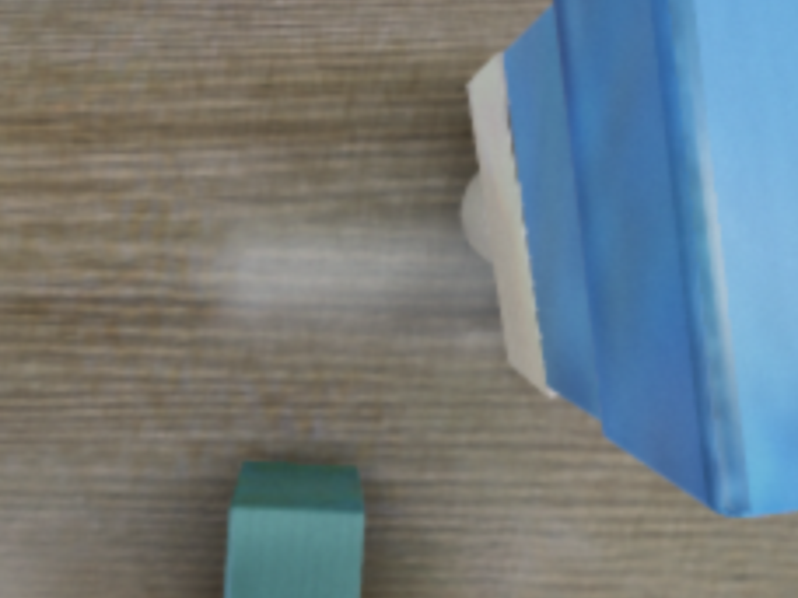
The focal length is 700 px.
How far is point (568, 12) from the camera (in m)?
0.085
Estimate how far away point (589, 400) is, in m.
0.101
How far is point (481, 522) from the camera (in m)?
0.183
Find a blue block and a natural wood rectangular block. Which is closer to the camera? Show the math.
Blue block: pixel (782, 134), depth ≈ 6.3 cm
Natural wood rectangular block: pixel (509, 267), depth ≈ 13.6 cm
Comparison: 6.3 < 13.6
Answer: blue block
